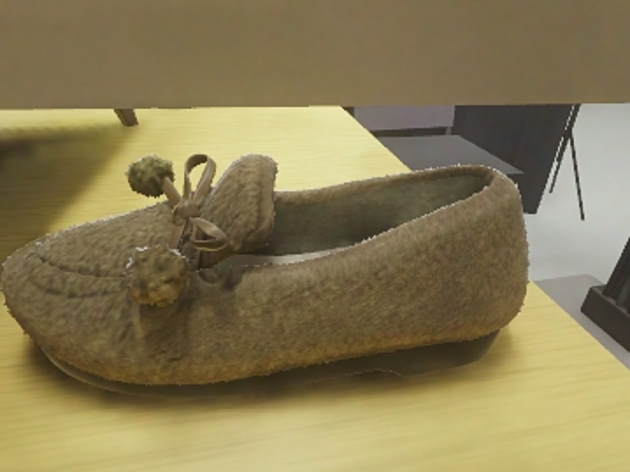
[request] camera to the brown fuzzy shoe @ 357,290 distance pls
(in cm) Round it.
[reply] 15cm
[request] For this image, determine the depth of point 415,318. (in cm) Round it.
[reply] 15cm
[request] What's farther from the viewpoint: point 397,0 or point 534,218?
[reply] point 534,218
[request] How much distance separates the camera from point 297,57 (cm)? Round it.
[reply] 8cm
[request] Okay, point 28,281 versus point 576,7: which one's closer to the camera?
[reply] point 576,7
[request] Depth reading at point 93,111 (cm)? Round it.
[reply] 61cm
